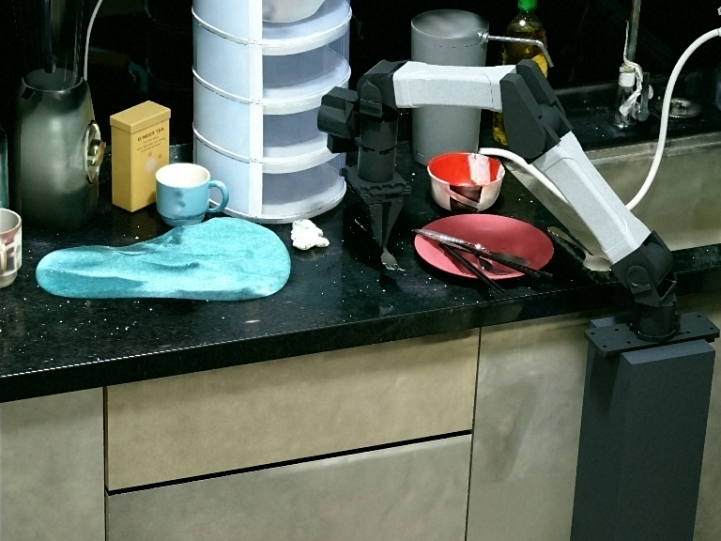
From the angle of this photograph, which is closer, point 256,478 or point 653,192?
point 256,478

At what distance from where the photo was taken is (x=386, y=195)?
3.732 m

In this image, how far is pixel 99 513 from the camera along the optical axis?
3.672m

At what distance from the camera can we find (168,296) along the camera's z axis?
12.153 feet

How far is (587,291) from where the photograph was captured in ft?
12.446

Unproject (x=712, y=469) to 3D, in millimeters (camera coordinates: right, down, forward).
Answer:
(590, 333, 4083)

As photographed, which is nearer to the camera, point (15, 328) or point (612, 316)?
point (15, 328)

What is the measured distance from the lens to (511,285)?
3781 mm

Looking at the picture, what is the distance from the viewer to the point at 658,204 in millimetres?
4337

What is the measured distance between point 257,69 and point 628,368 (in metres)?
0.753

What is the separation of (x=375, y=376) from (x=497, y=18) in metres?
0.802

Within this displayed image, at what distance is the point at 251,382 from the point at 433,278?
0.344 metres

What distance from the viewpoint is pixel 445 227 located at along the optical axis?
3.909 metres

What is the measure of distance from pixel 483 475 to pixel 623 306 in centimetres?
35.4

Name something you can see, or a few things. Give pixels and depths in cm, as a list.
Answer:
- red bowl (462, 195): 393.4 cm
- turquoise cloth (226, 258): 379.7 cm
- metal spoon (597, 260): 385.8 cm
- yellow carton (136, 139): 389.9 cm

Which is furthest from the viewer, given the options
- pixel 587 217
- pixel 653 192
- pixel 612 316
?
pixel 653 192

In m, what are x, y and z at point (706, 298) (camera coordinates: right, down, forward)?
(0.556, 0.045, 3.910)

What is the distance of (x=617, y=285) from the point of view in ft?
12.501
